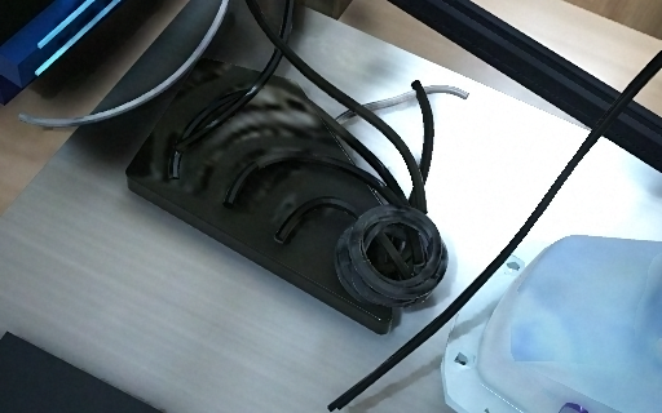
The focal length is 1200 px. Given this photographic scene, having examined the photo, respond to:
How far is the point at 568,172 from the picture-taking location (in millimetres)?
645

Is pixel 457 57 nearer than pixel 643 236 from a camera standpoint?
No

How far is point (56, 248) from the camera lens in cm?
83.0

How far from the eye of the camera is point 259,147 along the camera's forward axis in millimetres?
862

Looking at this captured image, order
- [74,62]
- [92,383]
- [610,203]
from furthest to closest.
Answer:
[74,62], [610,203], [92,383]

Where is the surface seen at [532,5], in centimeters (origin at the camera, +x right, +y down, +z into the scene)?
(16.7, -16.7, 99.9)

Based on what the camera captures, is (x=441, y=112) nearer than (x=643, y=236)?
No

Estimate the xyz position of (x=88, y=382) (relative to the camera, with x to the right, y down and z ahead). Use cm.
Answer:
(-15.3, 11.2, 76.0)

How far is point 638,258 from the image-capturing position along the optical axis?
2.229 feet

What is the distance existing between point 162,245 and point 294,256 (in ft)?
0.314

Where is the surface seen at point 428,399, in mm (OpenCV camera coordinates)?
(63, 125, 779)

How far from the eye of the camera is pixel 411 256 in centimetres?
81.3

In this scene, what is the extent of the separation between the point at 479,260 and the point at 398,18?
0.800 feet

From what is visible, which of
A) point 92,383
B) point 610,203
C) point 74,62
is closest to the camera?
point 92,383

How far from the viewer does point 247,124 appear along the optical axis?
873 millimetres

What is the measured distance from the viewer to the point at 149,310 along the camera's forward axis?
0.806 metres

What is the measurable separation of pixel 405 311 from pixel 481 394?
106 millimetres

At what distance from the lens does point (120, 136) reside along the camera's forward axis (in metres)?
0.888

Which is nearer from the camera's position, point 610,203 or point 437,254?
point 437,254

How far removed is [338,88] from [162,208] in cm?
17.3

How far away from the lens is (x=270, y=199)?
32.94 inches

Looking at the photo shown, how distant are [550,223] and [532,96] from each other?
12.9 cm

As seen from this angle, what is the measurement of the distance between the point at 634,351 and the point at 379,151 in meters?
0.305
